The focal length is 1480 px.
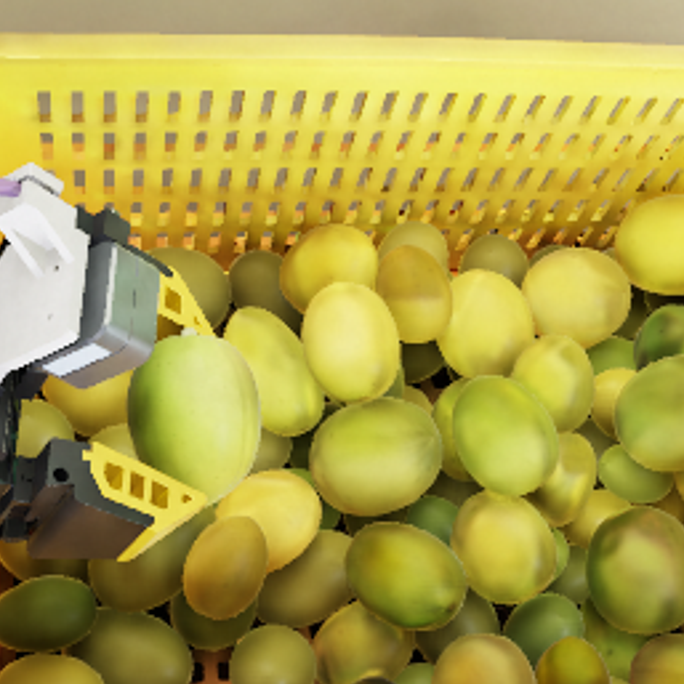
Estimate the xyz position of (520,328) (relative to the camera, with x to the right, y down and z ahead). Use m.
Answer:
(0.104, -0.008, 0.858)

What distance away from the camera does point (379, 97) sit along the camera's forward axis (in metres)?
0.760

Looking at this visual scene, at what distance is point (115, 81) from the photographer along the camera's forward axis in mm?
723

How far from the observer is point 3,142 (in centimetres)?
76.8

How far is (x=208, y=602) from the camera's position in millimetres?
770

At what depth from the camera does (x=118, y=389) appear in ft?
2.780

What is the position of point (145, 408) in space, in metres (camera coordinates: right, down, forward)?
(-0.079, 0.027, 0.608)

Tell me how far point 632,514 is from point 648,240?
0.165 metres

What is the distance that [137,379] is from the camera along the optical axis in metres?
0.614

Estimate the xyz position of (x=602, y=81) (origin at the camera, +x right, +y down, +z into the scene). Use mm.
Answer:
(134, -133, 762)

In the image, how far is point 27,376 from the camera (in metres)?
0.574

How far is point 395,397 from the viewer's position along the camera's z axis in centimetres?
86.2

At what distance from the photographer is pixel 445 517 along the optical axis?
2.756ft
